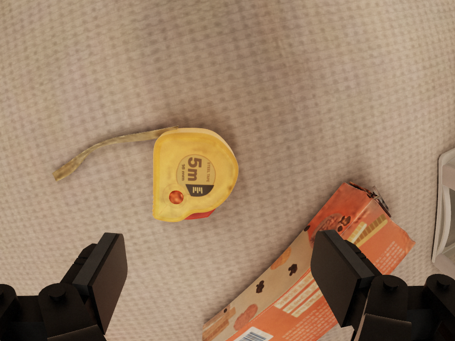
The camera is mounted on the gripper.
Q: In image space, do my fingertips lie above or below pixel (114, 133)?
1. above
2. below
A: 2
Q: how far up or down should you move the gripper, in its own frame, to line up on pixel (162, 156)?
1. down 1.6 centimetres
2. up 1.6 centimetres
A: 2
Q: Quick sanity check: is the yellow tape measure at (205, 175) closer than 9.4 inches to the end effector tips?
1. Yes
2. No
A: 1
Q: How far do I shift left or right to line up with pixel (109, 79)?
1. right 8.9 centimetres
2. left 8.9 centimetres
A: 2
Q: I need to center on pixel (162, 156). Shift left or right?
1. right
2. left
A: 2
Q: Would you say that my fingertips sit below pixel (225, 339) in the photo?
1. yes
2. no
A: 2
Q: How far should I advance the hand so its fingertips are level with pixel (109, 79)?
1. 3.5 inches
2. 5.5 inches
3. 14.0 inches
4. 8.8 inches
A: 2
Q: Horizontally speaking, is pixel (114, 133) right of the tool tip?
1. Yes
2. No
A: 2
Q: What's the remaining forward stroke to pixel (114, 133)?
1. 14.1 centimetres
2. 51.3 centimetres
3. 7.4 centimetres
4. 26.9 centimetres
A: 1
